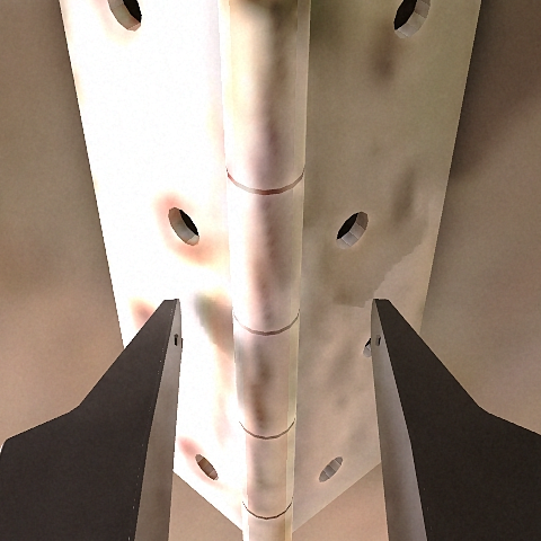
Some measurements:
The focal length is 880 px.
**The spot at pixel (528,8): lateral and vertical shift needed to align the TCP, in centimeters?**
2.7 centimeters right and 3.7 centimeters up

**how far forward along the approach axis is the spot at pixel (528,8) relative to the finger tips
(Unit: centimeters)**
0.6 centimeters

